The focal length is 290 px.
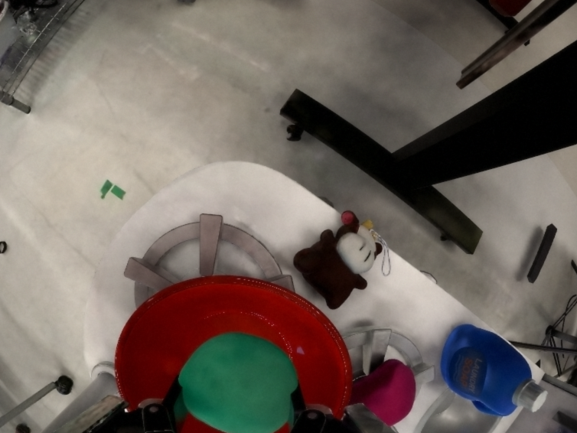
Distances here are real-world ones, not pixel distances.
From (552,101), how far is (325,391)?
32.6 centimetres

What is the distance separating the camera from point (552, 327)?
736mm

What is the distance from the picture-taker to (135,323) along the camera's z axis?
156 mm

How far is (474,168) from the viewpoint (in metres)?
0.381

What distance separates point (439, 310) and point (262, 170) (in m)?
0.221

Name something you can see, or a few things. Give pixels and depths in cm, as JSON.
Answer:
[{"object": "blue detergent bottle", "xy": [478, 372], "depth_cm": 19.5}, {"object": "green round toy", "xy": [252, 379], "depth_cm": 12.5}]

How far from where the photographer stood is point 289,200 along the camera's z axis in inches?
9.72

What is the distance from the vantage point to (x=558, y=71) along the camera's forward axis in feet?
0.543

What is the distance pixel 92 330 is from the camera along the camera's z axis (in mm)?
224

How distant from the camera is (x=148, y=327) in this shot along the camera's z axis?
17.3 cm

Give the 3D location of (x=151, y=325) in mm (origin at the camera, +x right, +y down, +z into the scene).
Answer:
(-92, 77, 176)

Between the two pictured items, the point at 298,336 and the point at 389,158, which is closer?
the point at 298,336

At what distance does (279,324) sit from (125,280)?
14.4 cm

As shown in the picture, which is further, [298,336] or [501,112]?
[501,112]

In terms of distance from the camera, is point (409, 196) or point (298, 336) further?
point (409, 196)

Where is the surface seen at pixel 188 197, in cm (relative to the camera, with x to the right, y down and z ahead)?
(-8.5, -1.6, 23.9)

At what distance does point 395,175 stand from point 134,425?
607 mm

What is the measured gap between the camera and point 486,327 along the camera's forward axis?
0.264 meters
